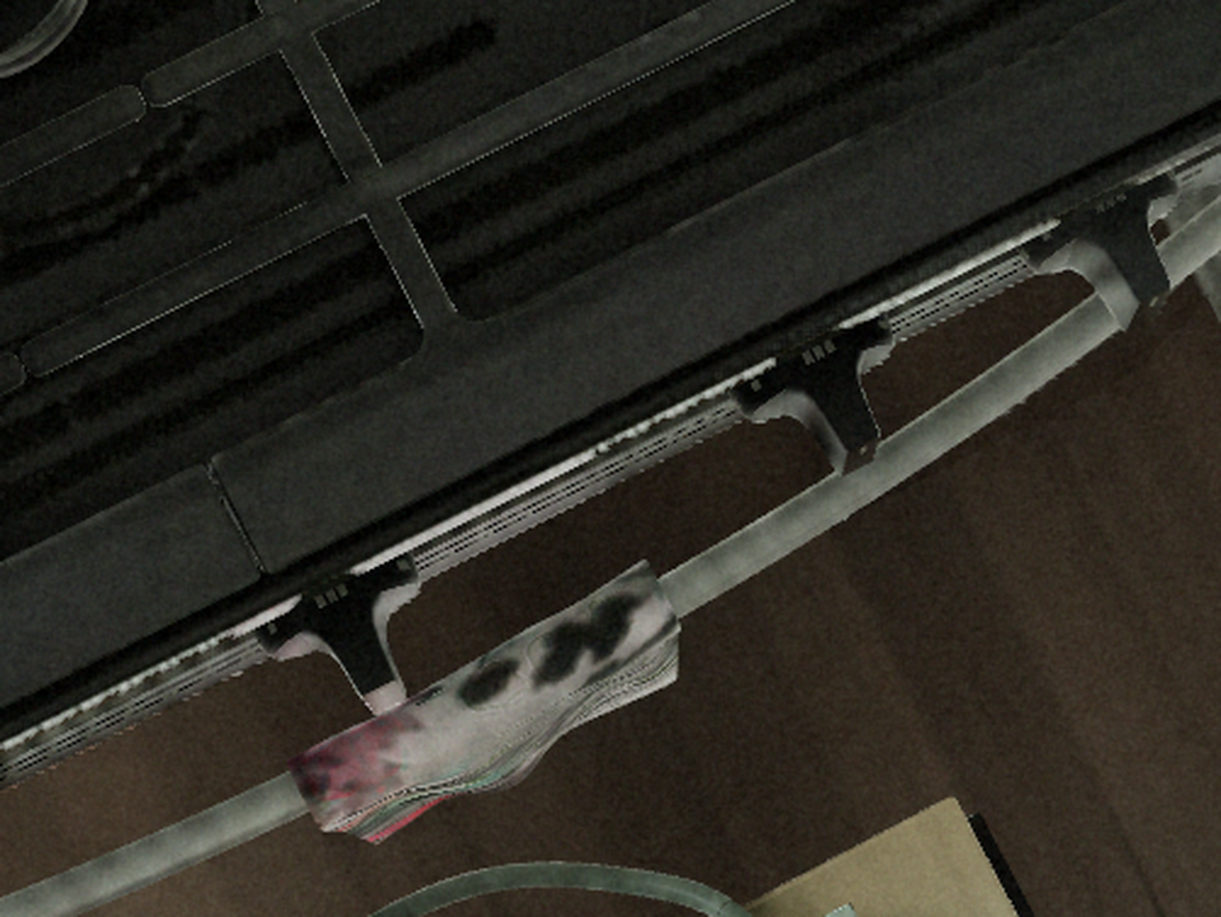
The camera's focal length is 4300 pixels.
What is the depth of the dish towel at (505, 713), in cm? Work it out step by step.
Physical size ≈ 12.6 cm
Edge pixels: (316, 820), (676, 618)
Size in the image = √((676 − 316)² + (820 − 618)²) = 413 px
Depth = focal length × physical size / size in the image = 4300 × 12.6 / 413 = 131.2 cm
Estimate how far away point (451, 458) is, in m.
1.16
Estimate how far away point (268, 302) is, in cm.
119.8
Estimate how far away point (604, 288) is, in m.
1.16
